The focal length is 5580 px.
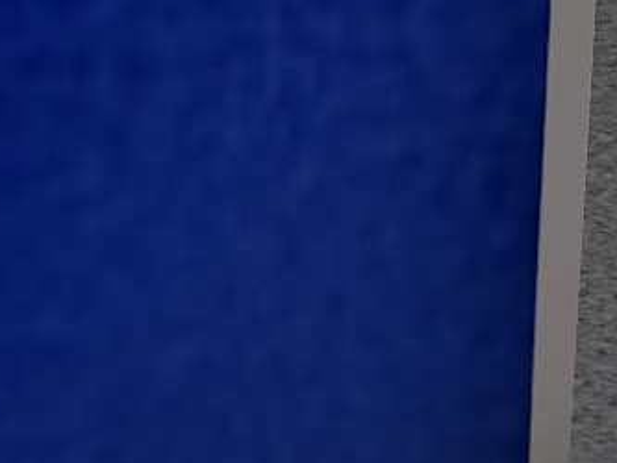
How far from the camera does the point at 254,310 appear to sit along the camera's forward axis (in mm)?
2608

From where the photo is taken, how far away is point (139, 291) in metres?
2.580

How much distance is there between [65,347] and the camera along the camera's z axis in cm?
257.8

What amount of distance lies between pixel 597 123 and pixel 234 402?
2.332m

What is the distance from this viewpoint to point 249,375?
2622mm

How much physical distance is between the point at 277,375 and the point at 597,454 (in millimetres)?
1754

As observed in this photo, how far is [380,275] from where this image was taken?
262.6 cm

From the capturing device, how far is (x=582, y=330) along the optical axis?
4.558m

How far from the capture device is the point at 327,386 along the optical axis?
264.1 cm

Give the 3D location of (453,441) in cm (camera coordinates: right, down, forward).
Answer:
(6.9, 10.1, 268.2)

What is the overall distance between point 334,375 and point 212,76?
17.6 centimetres

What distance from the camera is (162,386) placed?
102.61 inches

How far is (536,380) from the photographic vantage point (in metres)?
2.682

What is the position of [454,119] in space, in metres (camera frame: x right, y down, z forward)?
(0.068, -0.052, 2.604)

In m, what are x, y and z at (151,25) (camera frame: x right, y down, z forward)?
(-0.071, -0.093, 2.524)
